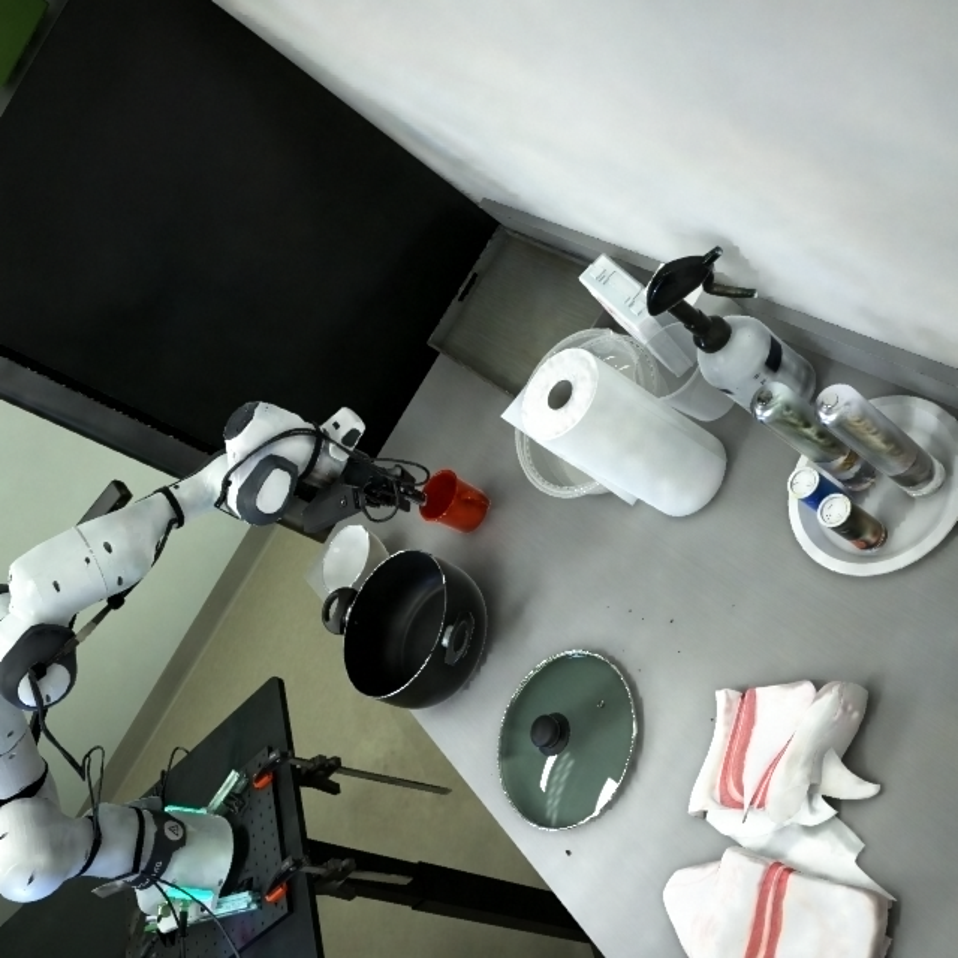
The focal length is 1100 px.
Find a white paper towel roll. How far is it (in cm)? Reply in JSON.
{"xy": [612, 439], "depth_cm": 136.5}
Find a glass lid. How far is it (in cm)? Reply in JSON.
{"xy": [583, 750], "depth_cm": 145.3}
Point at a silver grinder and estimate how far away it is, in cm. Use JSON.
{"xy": [856, 433], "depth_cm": 115.6}
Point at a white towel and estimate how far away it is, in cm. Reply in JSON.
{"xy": [755, 743], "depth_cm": 128.7}
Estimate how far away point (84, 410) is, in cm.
189.9
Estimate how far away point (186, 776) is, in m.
2.101
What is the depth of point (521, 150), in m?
1.449
